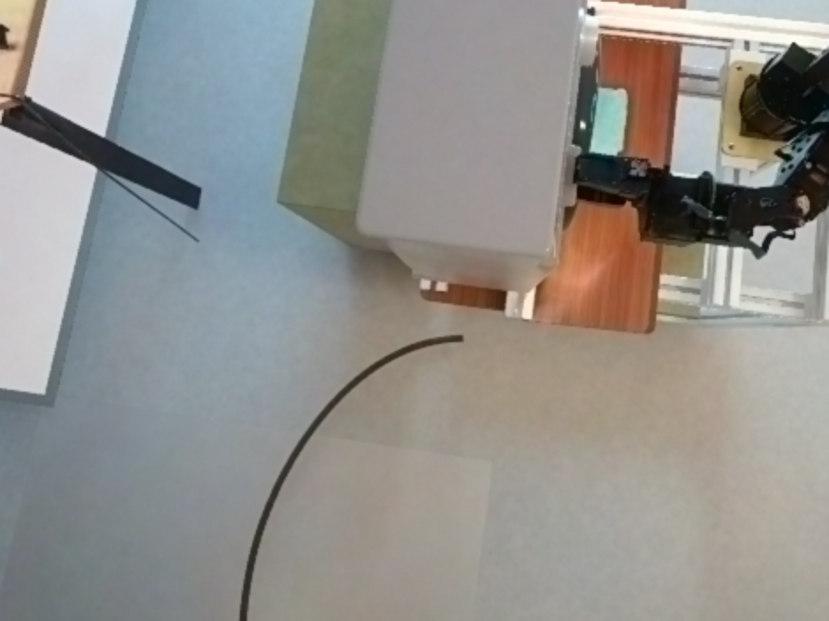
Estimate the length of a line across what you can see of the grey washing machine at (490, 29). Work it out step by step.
True size: about 14.1 cm
Endpoints: (389, 18), (576, 40)
Apparent size = sqrt((576 - 389)^2 + (40 - 18)^2) = 188 px
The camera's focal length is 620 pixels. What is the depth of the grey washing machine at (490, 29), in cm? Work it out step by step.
Depth = focal length * true size / apparent size = 620 * 14.1 / 188 = 46.5 cm
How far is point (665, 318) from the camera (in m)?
1.513
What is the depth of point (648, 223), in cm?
47.8
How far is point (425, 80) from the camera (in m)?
0.455
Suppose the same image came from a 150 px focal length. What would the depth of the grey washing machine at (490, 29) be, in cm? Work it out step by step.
Depth = focal length * true size / apparent size = 150 * 14.1 / 188 = 11.2 cm
